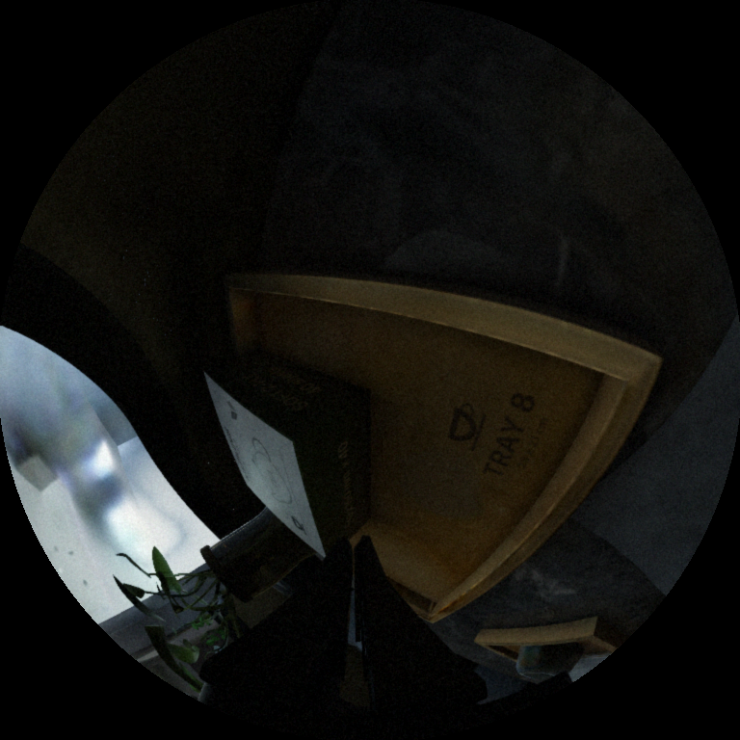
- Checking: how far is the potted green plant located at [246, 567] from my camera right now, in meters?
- 0.15m
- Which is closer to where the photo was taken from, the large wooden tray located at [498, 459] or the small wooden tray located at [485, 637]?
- The large wooden tray
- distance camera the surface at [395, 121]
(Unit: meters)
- 0.07m
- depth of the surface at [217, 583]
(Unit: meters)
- 0.15m
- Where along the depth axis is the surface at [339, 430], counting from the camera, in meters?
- 0.11m
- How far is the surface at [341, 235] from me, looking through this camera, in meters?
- 0.11m
